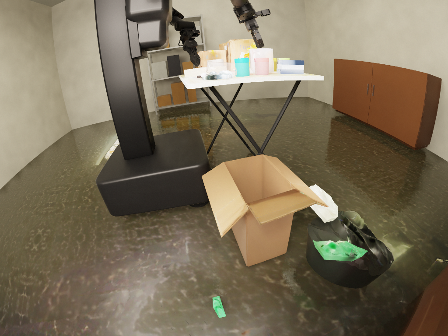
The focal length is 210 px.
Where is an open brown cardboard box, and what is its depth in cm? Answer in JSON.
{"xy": [265, 195], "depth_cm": 98.5}
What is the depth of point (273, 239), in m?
0.762
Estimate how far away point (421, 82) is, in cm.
123.4
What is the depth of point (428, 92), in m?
1.219
